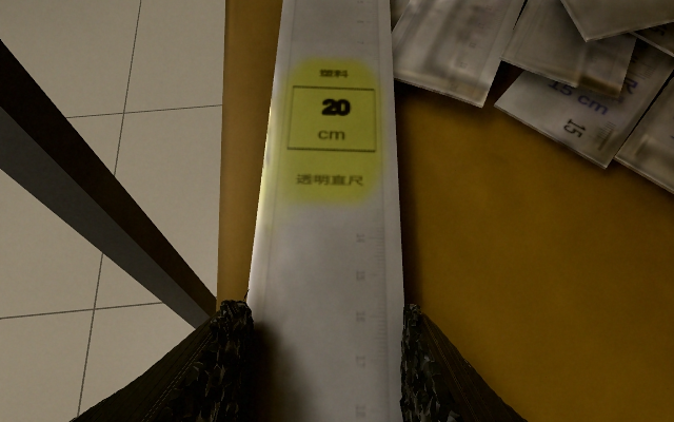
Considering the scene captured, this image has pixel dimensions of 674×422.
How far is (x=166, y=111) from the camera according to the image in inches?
53.51

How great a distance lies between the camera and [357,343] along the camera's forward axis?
0.335 feet

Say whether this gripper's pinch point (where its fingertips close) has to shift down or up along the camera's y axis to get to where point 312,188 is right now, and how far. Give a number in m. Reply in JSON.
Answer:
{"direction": "up", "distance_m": 0.032}

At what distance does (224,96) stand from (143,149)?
4.154ft

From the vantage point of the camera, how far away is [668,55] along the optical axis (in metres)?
0.151

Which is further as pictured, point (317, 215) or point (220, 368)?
point (317, 215)

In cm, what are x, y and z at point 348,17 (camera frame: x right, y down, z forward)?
(0.4, -6.6, 15.4)

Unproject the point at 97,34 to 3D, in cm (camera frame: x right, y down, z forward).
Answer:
(-80.5, -59.2, 151.3)

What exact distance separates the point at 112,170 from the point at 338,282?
4.338 ft

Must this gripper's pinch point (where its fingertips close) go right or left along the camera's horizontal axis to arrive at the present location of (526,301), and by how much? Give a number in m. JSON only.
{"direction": "right", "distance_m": 0.051}

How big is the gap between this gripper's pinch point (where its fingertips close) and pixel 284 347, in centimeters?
1.0

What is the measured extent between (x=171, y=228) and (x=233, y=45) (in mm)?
1099

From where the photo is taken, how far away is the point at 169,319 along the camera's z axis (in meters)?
1.070

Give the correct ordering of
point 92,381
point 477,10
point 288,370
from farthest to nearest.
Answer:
point 92,381
point 477,10
point 288,370

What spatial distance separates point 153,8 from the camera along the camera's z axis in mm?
1569

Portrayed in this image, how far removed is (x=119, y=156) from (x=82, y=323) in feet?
1.554

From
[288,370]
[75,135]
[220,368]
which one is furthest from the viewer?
[75,135]

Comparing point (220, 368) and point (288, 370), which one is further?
point (288, 370)

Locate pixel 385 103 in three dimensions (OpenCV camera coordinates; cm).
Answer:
(1.5, -3.2, 13.6)

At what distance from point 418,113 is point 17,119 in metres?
0.283

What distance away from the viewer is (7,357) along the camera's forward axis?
103.2 cm

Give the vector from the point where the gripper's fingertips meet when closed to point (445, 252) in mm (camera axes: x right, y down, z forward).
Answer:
(32, -15, 21)

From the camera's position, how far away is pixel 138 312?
1.077 meters

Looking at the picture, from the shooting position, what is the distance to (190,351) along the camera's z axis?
74 mm

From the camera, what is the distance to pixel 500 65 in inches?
6.08

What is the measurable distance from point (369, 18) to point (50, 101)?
0.290m

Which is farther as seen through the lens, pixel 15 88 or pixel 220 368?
pixel 15 88
